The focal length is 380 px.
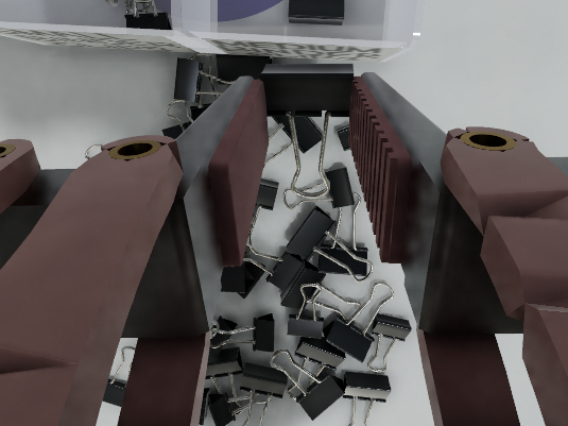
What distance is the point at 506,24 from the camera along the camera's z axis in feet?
0.554

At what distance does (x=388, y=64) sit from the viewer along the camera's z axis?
0.581ft

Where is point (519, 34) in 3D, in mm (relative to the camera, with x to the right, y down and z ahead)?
(112, -85, 170)

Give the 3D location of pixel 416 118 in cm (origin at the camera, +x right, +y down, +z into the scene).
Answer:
(2.4, -1.7, 6.6)

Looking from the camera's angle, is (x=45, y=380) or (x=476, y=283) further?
(x=476, y=283)

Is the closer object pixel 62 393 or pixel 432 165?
pixel 62 393

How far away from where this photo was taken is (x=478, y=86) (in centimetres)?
17.8

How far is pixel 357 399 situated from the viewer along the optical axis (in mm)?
234

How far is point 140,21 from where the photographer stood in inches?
6.67

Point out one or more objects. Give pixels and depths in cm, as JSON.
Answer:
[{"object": "medium black clip", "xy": [299, 95], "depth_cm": 10.3}, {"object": "small black clip", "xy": [383, 327], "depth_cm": 21.1}]

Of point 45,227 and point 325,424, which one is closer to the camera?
point 45,227

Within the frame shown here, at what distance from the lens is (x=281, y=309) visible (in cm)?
21.9

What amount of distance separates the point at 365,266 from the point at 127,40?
0.150 meters

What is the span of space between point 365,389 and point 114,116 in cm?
19.7

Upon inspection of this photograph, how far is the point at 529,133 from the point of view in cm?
18.3

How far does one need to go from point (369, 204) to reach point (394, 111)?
0.061 feet

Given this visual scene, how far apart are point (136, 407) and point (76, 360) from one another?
0.105 feet

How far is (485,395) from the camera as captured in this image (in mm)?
47
